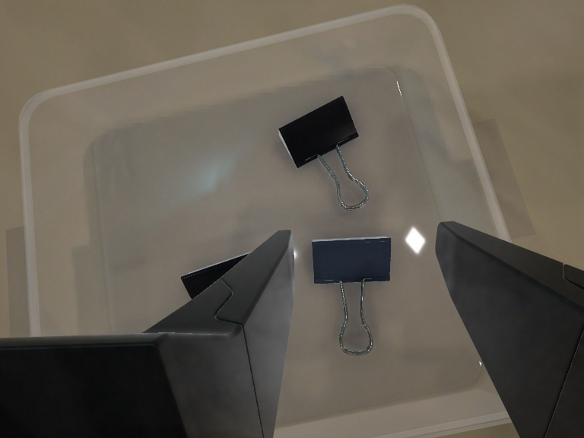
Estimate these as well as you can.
Out of pixel x=243, y=14 and the dark blue binder clip at pixel x=346, y=257, which is closer in?
the dark blue binder clip at pixel x=346, y=257

Out of pixel x=4, y=133 and the large black binder clip at pixel x=329, y=134, which is closer in?
the large black binder clip at pixel x=329, y=134

Out of pixel x=84, y=369 and pixel x=581, y=131, which is closer in?
pixel x=84, y=369

I need the actual distance from pixel x=328, y=138 to the dark blue binder clip at pixel x=346, y=257, not the on-screen one.
approximately 2.1 inches

depth from camera for pixel x=568, y=245
approximately 6.1 inches

Along the viewing direction, how far away is pixel x=328, y=138?
approximately 6.4 inches

